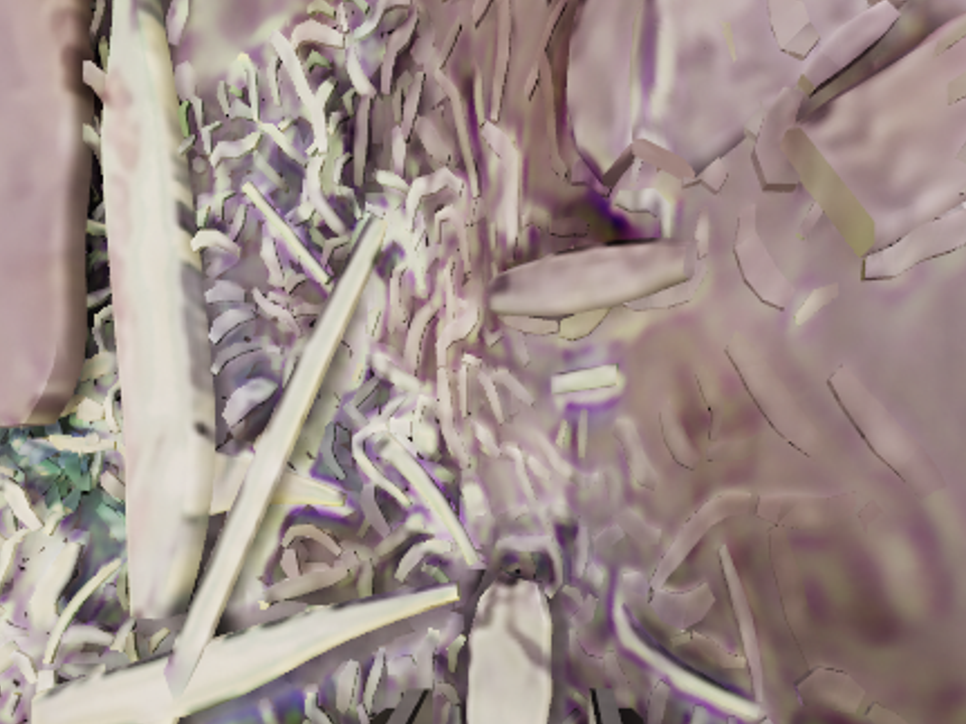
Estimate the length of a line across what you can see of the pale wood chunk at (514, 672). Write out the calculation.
Physical size ≈ 2.8 cm
Edge pixels: (468, 671), (551, 673)
Size in pixels = √((551 − 468)² + (673 − 671)²) = 83 px
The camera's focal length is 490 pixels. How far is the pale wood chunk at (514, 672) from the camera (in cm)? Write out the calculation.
Depth = focal length × physical size / size in pixels = 490 × 2.8 / 83 = 16.5 cm
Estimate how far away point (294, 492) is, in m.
0.182
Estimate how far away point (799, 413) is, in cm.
11.3
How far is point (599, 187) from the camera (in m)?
0.135
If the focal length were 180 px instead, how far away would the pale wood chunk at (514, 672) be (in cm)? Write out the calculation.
Depth = focal length × physical size / size in pixels = 180 × 2.8 / 83 = 6.1 cm
